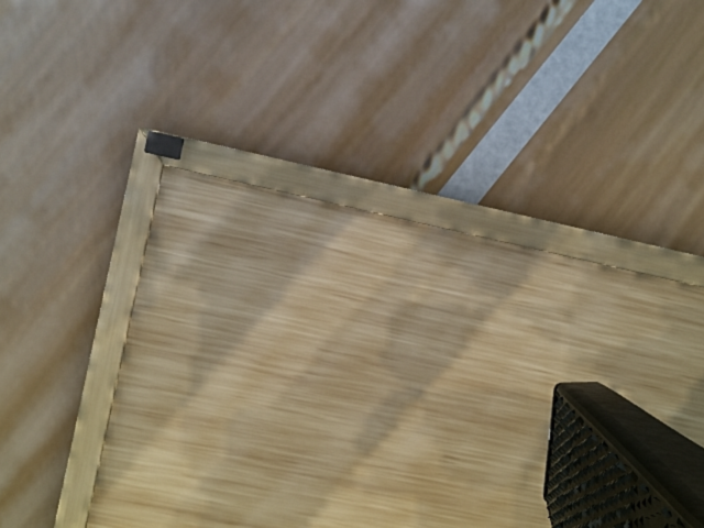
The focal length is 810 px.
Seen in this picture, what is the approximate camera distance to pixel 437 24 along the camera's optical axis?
259mm

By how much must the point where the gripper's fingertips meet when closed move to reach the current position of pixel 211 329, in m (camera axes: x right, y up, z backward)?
(-0.028, 0.007, -0.113)

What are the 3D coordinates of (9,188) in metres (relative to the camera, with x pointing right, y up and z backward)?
(-0.106, 0.023, -0.252)

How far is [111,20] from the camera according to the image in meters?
0.253

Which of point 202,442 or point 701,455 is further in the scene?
point 202,442

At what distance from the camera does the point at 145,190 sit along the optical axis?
231 millimetres

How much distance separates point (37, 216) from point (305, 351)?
9.4 cm

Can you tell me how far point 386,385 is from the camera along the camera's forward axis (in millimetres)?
238

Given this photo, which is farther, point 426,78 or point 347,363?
point 426,78

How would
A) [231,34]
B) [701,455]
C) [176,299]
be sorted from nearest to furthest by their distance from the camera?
[701,455]
[176,299]
[231,34]

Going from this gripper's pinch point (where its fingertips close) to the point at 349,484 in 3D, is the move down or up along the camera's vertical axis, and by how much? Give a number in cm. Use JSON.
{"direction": "down", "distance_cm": 3.9}

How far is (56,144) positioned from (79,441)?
91mm

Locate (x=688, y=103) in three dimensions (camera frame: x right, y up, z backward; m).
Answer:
(0.111, 0.053, -0.264)

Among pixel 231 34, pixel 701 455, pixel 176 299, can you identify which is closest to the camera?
pixel 701 455

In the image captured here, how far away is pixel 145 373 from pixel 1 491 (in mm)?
66

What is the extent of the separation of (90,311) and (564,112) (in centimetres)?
16.4

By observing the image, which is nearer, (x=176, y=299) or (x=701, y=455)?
(x=701, y=455)

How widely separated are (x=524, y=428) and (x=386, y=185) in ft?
0.273

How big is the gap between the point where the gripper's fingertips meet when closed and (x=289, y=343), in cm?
11.4

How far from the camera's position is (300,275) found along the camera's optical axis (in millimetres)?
236

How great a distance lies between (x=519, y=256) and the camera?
24.0cm

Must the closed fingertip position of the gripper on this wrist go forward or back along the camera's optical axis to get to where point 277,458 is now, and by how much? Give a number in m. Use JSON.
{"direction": "forward", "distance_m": 0.114}

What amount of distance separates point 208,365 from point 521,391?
0.093m

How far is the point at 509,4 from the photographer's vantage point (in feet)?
0.855

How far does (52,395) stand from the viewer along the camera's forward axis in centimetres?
25.4

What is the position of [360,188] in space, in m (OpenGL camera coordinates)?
(0.002, 0.022, -0.235)

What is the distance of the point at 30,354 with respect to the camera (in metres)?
0.254
